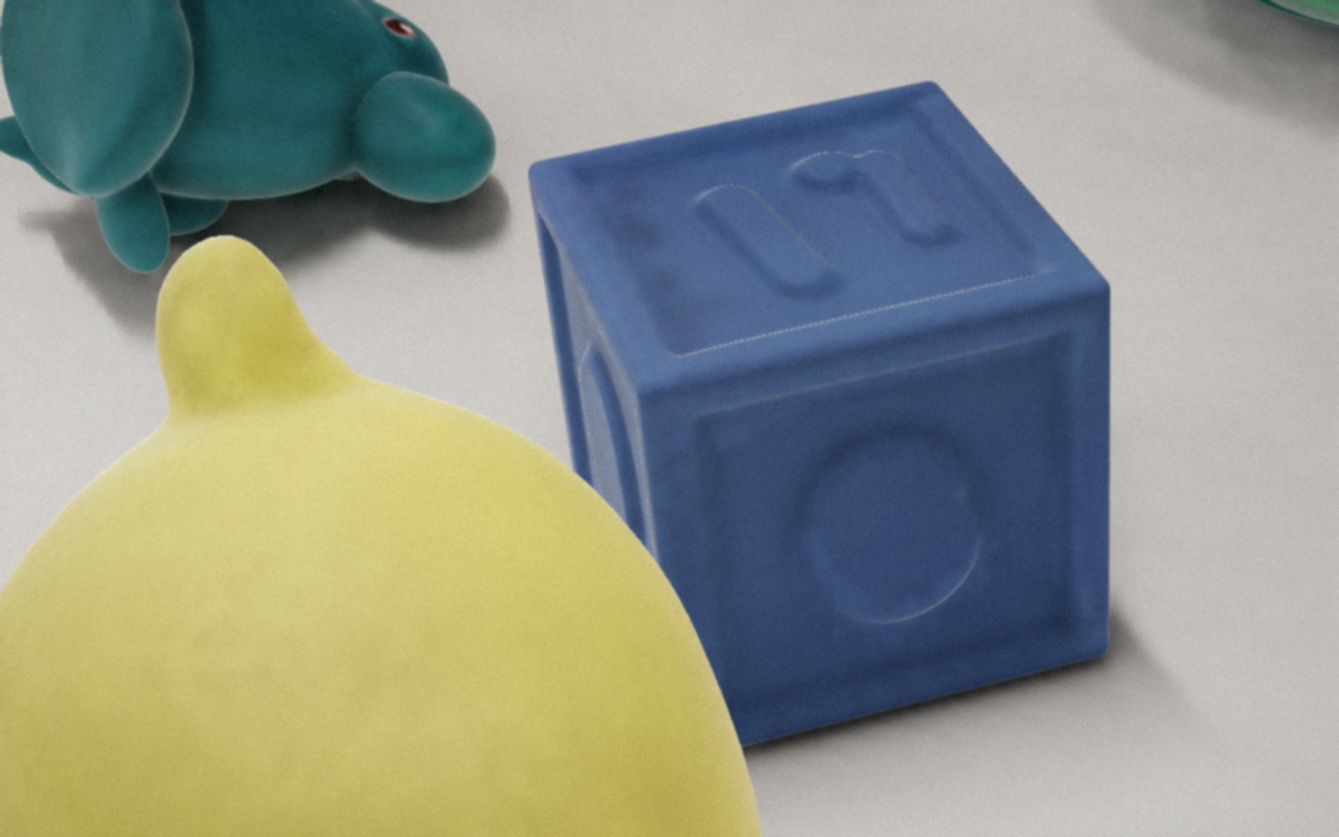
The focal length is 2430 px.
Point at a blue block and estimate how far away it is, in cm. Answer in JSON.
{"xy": [881, 449], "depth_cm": 26.8}
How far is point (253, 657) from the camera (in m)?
0.11
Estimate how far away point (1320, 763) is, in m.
0.28
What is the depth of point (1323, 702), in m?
0.28
